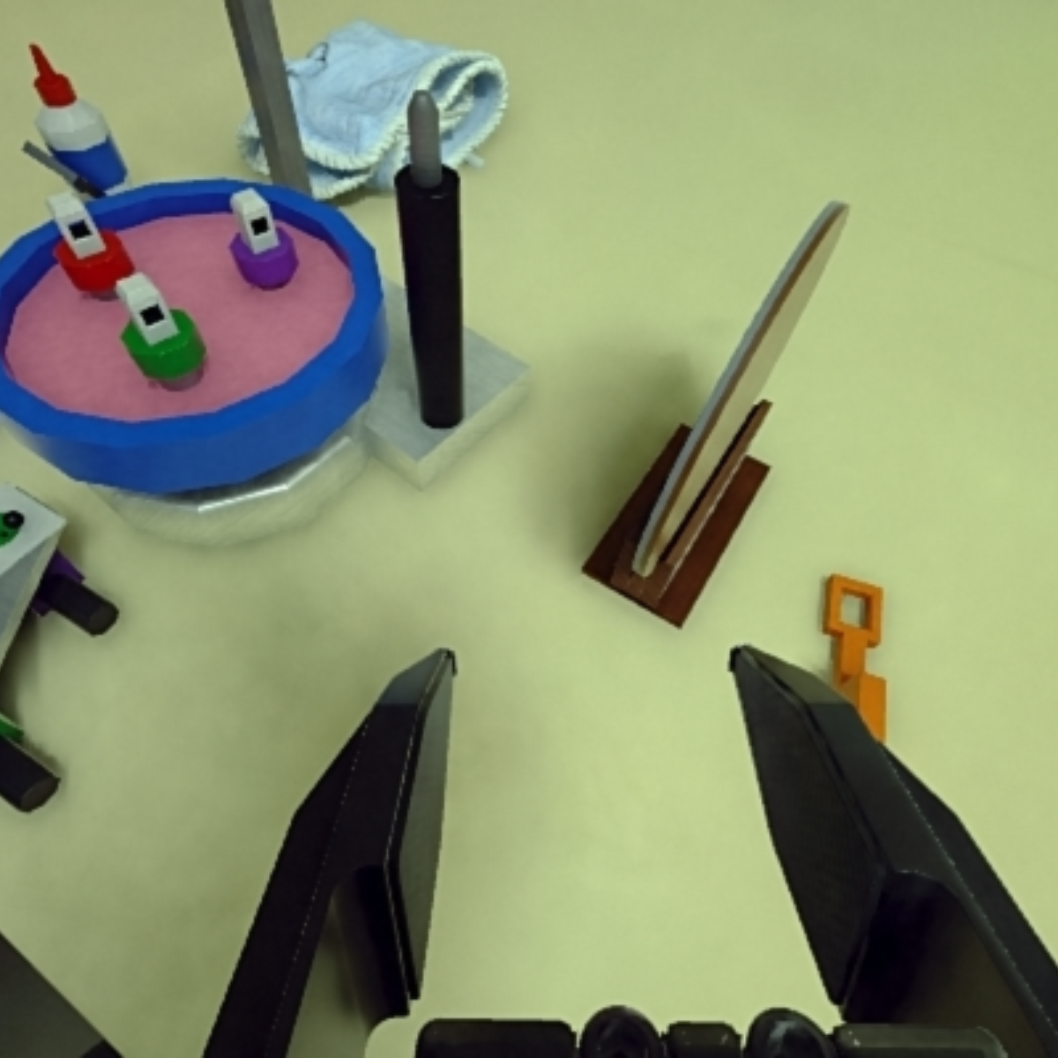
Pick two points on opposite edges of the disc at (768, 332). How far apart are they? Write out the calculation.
Actual size ≈ 12.8 cm
Opposite edges: (636, 571), (842, 201)
Size in the image = √((842 − 636)² + (571 − 201)²) = 423 px
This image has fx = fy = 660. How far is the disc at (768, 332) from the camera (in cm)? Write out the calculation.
Depth = focal length × actual size / size in the image = 660 × 12.8 / 423 = 20.0 cm
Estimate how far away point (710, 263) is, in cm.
42.5
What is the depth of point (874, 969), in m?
0.07
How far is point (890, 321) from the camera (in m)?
0.40
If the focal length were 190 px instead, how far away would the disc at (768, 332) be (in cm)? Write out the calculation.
Depth = focal length × actual size / size in the image = 190 × 12.8 / 423 = 5.7 cm
